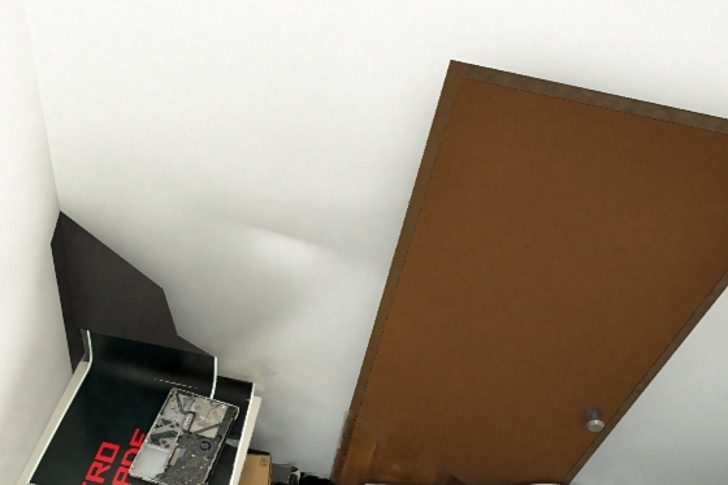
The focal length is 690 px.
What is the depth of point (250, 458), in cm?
223.5
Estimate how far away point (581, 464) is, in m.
2.329
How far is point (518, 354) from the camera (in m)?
1.985
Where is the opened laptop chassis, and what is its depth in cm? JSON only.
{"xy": [185, 473], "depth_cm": 199.3}
